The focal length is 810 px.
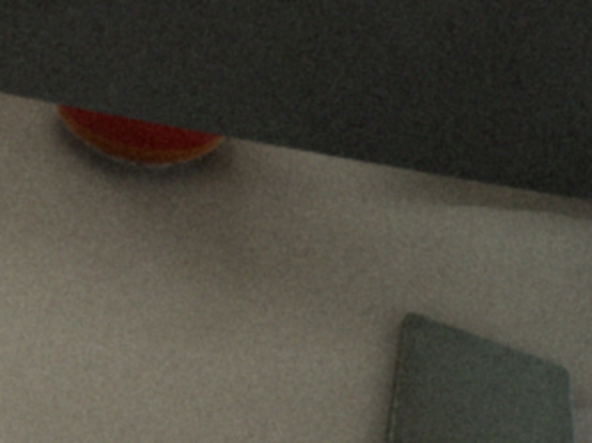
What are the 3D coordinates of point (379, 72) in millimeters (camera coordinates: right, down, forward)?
(13, -24, 129)

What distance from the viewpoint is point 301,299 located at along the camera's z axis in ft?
0.865

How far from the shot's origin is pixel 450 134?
139 millimetres

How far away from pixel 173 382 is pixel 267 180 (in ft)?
0.347

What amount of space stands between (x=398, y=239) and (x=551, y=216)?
0.273ft

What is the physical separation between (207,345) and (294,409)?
0.032 metres

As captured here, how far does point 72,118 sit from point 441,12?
19.0 centimetres

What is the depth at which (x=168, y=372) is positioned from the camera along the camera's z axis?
8.92 inches

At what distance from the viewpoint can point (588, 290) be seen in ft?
1.019

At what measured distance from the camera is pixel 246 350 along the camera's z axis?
9.48 inches

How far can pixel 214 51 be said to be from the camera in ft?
0.412

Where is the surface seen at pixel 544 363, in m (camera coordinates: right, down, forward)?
(0.082, 0.047, 0.264)

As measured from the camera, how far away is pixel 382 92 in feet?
0.434

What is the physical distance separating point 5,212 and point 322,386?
114 mm

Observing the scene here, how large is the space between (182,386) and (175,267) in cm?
4.7

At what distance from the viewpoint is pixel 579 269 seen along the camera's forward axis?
320 millimetres

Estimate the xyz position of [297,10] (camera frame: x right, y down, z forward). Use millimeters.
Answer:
(0, -32, 121)

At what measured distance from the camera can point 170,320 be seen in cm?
24.2
